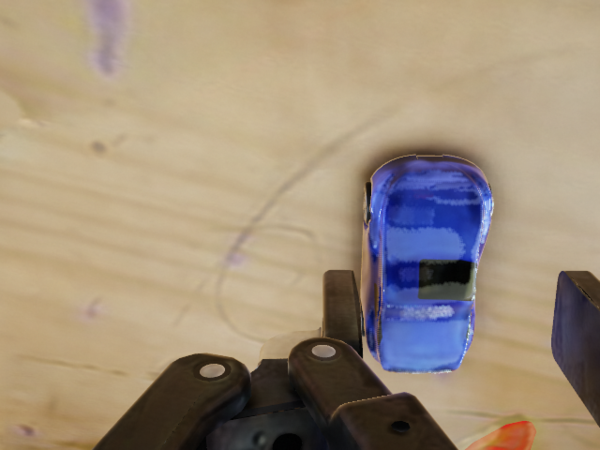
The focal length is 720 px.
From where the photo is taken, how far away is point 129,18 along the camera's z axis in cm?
17.4

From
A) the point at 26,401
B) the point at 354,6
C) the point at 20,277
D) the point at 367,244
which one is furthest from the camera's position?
the point at 26,401

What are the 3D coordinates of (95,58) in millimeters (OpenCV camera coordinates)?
(-51, -41, 180)

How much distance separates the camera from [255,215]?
0.209 metres

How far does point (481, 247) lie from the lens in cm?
19.8

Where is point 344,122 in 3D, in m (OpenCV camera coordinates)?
(0.012, -0.027, 0.191)

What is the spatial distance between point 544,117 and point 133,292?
5.18 inches

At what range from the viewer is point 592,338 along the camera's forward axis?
14.5cm

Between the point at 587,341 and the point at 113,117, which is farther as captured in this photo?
the point at 113,117

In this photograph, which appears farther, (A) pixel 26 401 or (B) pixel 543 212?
(A) pixel 26 401

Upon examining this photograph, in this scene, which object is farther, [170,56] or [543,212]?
[543,212]

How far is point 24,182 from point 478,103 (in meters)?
0.126

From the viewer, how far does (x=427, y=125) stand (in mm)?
191

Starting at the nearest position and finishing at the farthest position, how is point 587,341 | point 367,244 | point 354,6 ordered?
point 587,341
point 354,6
point 367,244

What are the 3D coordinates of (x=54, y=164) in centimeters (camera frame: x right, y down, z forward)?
(-6.7, -1.7, 19.8)

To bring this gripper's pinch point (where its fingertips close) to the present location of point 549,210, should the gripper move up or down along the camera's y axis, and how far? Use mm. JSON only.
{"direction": "up", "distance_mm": 23}

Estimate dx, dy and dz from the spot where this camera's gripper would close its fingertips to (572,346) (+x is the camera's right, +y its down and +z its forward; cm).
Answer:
(2.3, 0.7, -1.5)

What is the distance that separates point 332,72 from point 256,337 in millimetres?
97

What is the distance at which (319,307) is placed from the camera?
0.758 ft

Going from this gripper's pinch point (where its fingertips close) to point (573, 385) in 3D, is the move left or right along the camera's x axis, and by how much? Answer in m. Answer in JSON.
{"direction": "right", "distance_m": 0.023}

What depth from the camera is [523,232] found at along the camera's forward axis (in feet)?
0.700

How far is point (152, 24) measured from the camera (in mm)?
175

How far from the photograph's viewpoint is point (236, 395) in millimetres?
112

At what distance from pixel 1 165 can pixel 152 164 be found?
0.041 metres

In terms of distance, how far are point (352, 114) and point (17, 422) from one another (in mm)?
173

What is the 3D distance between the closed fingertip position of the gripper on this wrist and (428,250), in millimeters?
25

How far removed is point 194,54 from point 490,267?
0.359 ft
